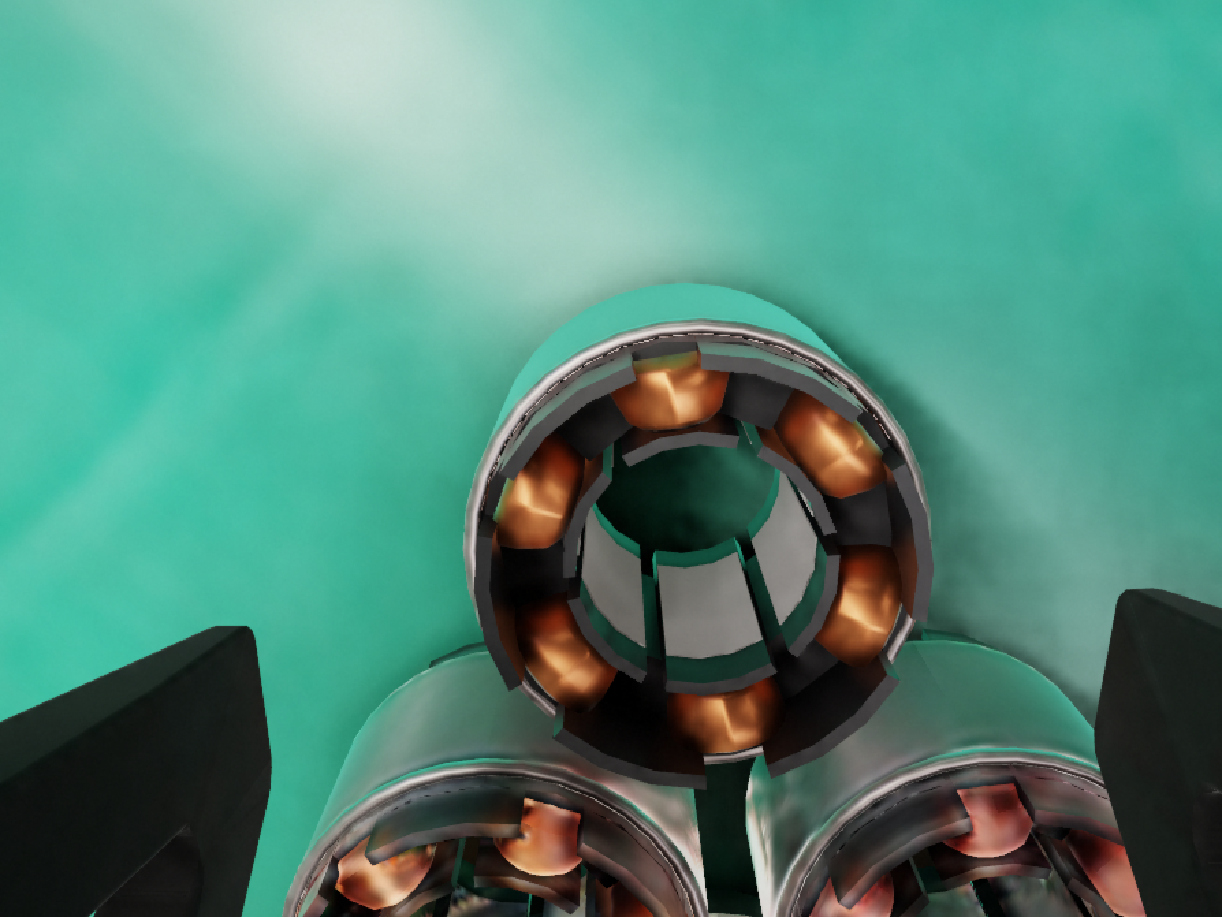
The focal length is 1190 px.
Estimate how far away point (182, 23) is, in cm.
13.6
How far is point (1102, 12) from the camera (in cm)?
13.6
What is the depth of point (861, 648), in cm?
11.0
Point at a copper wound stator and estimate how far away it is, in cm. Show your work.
Pixel: (666, 697)
Opposite edges: (604, 769), (798, 319)
Size in the image = √((798 − 604)² + (769 − 319)²) = 490 px
Actual size ≈ 4.5 cm
Depth = focal length × actual size ÷ size in the image = 1190 × 4.5 ÷ 490 = 10.9 cm
